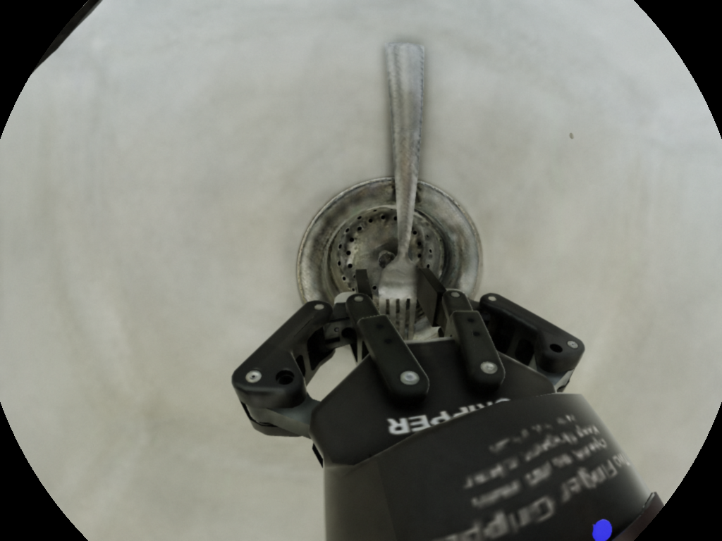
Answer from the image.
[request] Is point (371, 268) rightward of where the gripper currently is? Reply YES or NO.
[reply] NO
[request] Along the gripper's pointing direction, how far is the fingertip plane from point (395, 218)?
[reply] 2.8 cm
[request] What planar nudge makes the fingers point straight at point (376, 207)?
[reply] 0.9 cm to the left, 4.6 cm up
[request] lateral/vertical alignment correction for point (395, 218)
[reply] 0.6 cm to the right, 3.7 cm up
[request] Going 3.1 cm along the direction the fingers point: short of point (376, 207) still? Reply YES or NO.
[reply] NO
